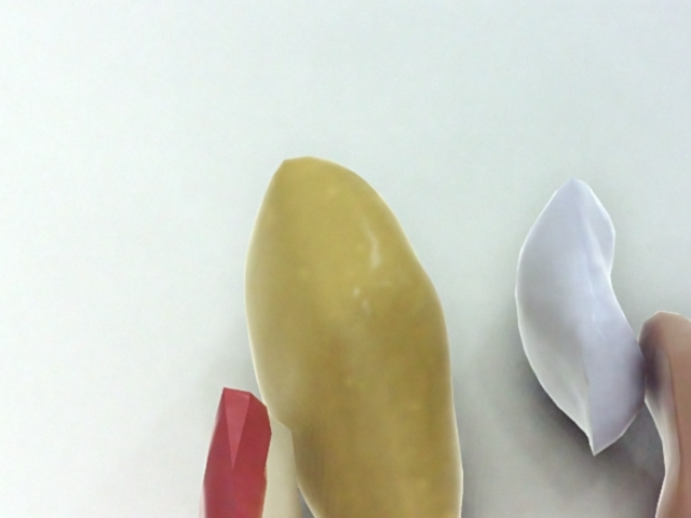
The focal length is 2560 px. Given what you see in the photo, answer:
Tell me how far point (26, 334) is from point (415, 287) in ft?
0.41

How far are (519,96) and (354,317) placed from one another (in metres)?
0.14

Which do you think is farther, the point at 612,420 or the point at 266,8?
the point at 266,8

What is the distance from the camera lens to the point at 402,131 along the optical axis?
1.986ft

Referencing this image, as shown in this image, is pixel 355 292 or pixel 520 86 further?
pixel 520 86

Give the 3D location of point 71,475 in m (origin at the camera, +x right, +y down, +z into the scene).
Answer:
(-0.060, 0.047, 0.561)

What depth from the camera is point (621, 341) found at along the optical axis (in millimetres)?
513

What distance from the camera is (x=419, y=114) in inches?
23.92

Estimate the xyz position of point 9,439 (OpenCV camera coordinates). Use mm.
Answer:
(-75, 40, 568)

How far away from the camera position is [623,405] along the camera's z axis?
51.8cm

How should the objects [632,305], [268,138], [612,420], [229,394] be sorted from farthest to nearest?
[268,138], [632,305], [612,420], [229,394]

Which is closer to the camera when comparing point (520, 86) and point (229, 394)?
point (229, 394)

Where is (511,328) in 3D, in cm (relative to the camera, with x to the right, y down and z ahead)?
(3.7, 1.6, 57.0)

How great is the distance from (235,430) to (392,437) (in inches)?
1.44

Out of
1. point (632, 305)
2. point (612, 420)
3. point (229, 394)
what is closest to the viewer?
point (229, 394)

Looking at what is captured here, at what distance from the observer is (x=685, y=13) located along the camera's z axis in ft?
2.02

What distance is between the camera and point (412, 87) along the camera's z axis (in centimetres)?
61.2

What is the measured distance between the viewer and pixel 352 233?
0.49m

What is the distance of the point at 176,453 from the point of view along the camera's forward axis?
0.56 m

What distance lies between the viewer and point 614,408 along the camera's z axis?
0.52m

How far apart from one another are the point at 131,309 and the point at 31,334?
23 mm

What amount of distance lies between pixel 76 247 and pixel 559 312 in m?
0.13

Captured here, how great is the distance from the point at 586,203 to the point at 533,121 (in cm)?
8.1
